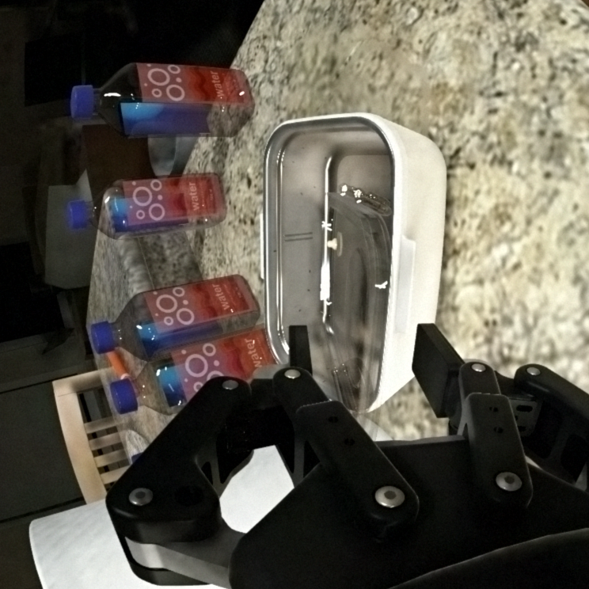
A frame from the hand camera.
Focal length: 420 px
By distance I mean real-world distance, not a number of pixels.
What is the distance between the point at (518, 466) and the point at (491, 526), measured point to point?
1.4 centimetres

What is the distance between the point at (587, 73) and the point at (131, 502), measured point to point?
25.3 centimetres

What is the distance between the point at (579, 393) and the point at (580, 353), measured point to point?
11.4 centimetres

